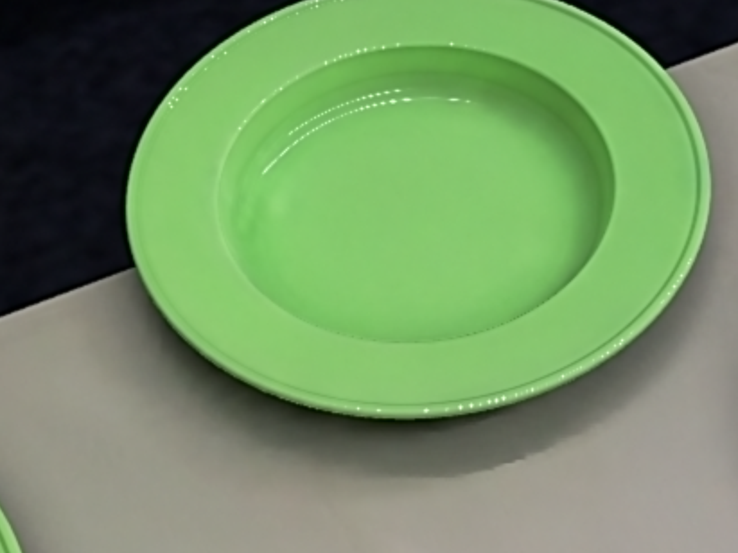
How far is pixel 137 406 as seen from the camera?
36.0 centimetres

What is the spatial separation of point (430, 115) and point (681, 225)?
73mm

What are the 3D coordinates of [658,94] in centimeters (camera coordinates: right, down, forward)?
(6.4, -4.1, 38.3)

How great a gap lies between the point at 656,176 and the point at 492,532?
8.7 cm

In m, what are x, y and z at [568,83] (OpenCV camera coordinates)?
(0.045, -0.044, 0.390)

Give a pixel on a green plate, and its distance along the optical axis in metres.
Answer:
[370,133], 0.401 metres

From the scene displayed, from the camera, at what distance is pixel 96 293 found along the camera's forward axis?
1.247ft

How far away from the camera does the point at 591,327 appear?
345 mm

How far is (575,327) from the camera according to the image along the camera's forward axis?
345mm

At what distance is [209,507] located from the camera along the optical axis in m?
0.343

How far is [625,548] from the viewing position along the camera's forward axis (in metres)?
0.332

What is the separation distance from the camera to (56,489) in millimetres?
348

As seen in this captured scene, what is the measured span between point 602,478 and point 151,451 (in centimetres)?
9.2

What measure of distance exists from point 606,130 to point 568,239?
0.085ft

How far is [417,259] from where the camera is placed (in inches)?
14.80
